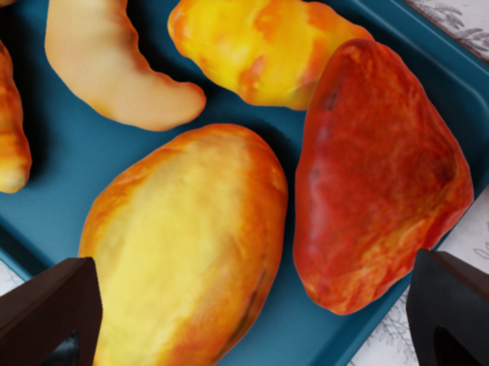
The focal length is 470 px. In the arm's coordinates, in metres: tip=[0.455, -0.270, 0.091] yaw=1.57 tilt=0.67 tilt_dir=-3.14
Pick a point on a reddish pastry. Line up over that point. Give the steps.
Reddish pastry: pixel (369, 235)
Where the gripper would land: (249, 260)
Error right in the image ≈ 0.060 m
Error up in the image ≈ 0.012 m
Image right, in the arm's axes = (cos(yaw), sin(yaw)) = (cos(1.57), sin(1.57)) = (0.001, 1.000)
Image up, in the arm's axes = (-sin(yaw), cos(yaw)) = (-1.000, 0.001)
Move = error right × image right + error up × image up = 0.060 × (0.001, 1.000) + 0.012 × (-1.000, 0.001) = (-0.012, 0.060) m
Target = tip + move = (0.455, -0.270) + (-0.012, 0.060) = (0.443, -0.210) m
Length of the move = √((-0.012)² + 0.060²) = 0.061 m
Lined up already (within 0.02 m)? 0.061 ≥ 0.02, so no
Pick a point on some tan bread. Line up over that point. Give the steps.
Tan bread: pixel (105, 66)
Where the gripper would land: (249, 260)
Error right in the image ≈ -0.079 m
Error up in the image ≈ 0.103 m
Image right, in the arm's axes = (cos(yaw), sin(yaw)) = (cos(1.57), sin(1.57)) = (0.001, 1.000)
Image up, in the arm's axes = (-sin(yaw), cos(yaw)) = (-1.000, 0.001)
Move = error right × image right + error up × image up = -0.079 × (0.001, 1.000) + 0.103 × (-1.000, 0.001) = (-0.103, -0.079) m
Target = tip + move = (0.455, -0.270) + (-0.103, -0.079) = (0.352, -0.349) m
Length of the move = √((-0.103)² + (-0.079)²) = 0.130 m
Lined up already (within 0.02 m)? 0.130 ≥ 0.02, so no
